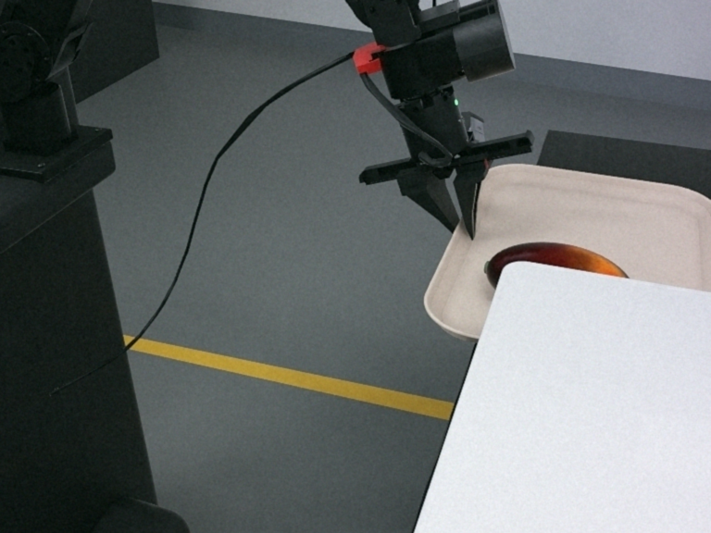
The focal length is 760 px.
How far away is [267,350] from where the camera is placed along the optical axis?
6.761 ft

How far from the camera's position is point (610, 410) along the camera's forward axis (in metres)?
0.422

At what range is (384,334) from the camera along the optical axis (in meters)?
2.117

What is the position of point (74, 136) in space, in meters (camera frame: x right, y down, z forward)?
(-0.296, -0.137, 0.805)

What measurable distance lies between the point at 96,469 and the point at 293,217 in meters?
1.605

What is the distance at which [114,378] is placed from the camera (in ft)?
3.768

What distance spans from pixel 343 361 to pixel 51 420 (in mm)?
1069

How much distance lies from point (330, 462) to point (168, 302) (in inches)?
31.33

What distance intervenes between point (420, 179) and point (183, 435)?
1.263 meters

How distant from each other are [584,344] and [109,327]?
814mm

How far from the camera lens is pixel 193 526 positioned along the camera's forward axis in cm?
158.1

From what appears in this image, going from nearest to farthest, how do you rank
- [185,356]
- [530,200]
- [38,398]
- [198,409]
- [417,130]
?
[417,130]
[530,200]
[38,398]
[198,409]
[185,356]

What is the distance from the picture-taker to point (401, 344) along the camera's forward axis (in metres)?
2.079

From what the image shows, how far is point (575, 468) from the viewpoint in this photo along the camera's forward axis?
1.270 feet

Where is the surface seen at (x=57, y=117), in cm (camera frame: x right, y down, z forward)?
(-30.0, -15.1, 77.1)

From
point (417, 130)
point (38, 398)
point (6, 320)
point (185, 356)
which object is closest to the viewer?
point (417, 130)

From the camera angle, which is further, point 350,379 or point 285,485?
point 350,379

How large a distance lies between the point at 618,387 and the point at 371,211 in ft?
7.505

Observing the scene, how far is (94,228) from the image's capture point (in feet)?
3.400

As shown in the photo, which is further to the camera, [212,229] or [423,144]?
[212,229]

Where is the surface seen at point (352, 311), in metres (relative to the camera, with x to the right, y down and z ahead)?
(-0.009, 0.130, 2.208)

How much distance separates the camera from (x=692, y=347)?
0.468 metres

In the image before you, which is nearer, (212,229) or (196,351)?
(196,351)
